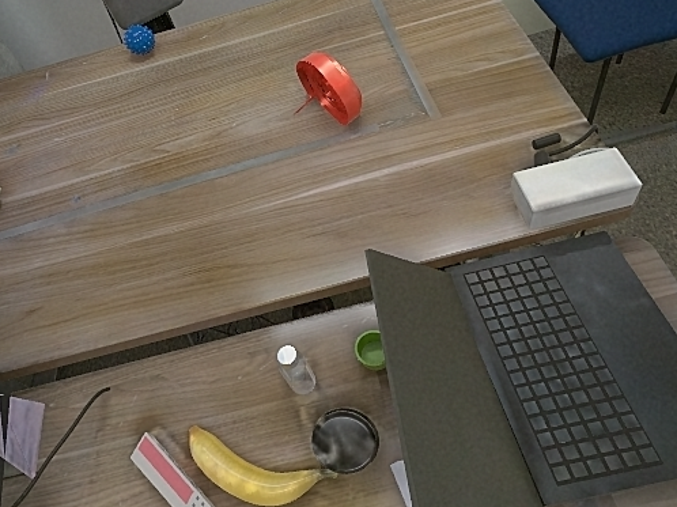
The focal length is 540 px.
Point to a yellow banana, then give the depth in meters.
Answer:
(258, 492), 0.622 meters

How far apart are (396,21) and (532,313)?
63.8cm

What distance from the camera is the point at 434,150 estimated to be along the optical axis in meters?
0.841

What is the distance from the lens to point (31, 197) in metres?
0.930

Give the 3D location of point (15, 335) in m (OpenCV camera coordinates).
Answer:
(-0.476, 0.118, 0.780)

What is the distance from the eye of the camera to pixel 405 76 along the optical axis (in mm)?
941

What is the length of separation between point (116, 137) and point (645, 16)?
4.812 ft

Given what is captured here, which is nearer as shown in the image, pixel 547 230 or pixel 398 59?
pixel 547 230

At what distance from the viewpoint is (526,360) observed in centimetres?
66.8

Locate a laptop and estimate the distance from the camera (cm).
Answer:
(543, 413), 63.5 cm

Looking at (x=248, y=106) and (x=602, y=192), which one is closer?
(x=602, y=192)

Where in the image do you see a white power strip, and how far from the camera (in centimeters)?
(592, 196), 70.0 centimeters

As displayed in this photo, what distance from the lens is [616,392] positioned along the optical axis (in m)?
0.635

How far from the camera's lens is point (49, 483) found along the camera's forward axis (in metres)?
0.697

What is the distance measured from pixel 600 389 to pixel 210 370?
484 mm

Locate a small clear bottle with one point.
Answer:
(294,378)

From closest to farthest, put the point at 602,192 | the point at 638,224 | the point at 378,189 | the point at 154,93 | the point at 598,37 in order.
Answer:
the point at 602,192 < the point at 378,189 < the point at 154,93 < the point at 598,37 < the point at 638,224

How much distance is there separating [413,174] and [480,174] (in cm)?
9.7

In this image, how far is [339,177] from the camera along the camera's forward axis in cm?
84.2

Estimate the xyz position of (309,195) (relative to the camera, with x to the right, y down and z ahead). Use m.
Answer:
(-0.047, -0.093, 0.833)

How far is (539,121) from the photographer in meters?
0.838
